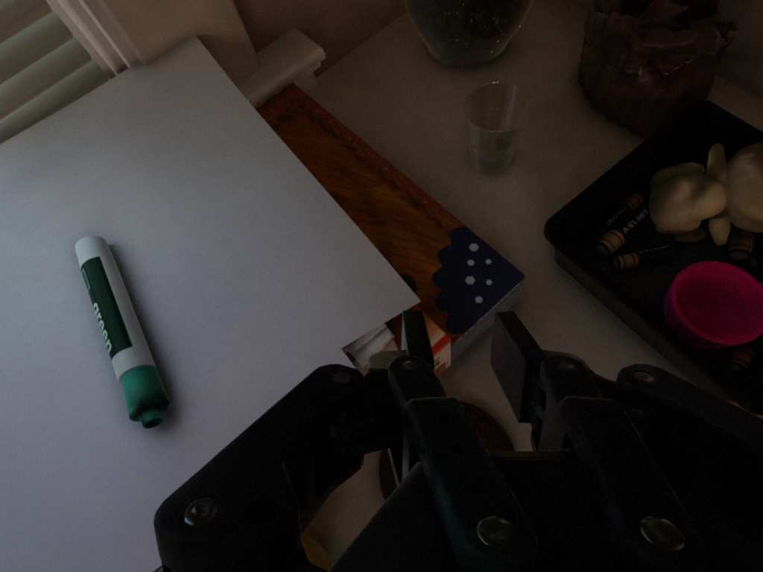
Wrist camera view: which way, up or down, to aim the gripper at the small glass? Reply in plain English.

To line up on the small glass, the camera view shows the gripper should go up.

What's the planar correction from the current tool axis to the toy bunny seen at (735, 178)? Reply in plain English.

To center the toy bunny on the tool axis, the gripper moves 21.5 cm to the right and 3.6 cm up.

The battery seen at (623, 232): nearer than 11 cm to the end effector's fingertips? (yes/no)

No

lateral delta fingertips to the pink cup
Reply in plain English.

Taken left-right from the claw, the pink cup is located 20.6 cm to the right.

